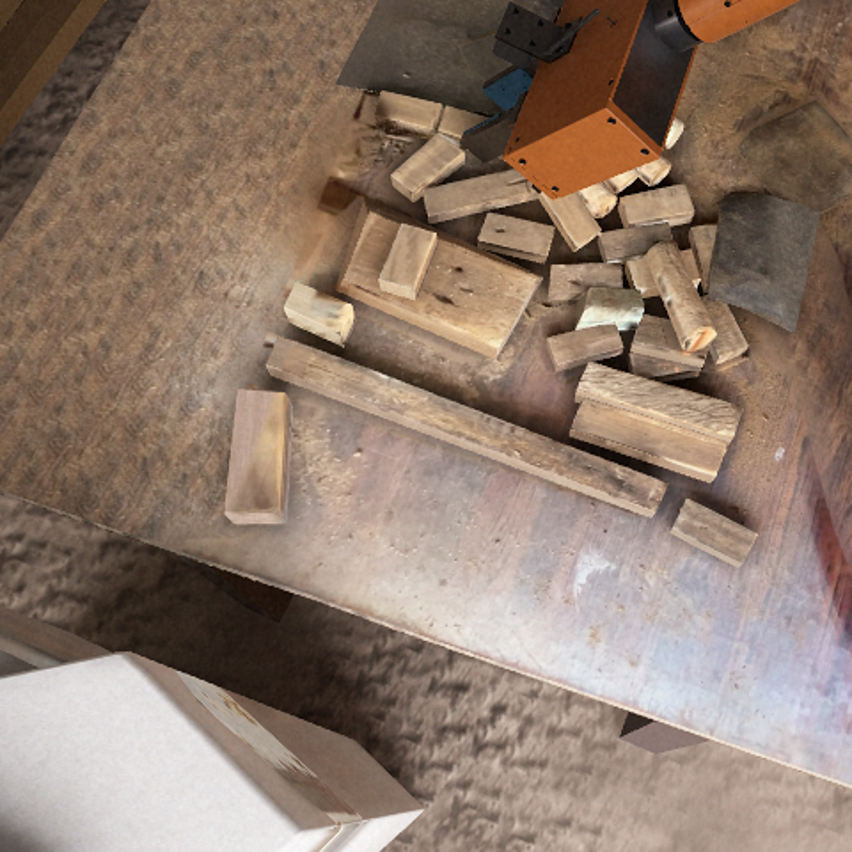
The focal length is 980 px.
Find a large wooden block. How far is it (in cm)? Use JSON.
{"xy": [465, 277], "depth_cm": 62.9}
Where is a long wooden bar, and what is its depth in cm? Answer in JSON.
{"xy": [524, 455], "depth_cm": 58.8}
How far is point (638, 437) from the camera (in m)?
0.594
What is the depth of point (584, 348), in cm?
61.9
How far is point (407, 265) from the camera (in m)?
0.616
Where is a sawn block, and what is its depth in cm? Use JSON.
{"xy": [648, 391], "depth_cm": 59.6}
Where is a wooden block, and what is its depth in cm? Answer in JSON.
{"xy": [270, 421], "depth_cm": 58.7}
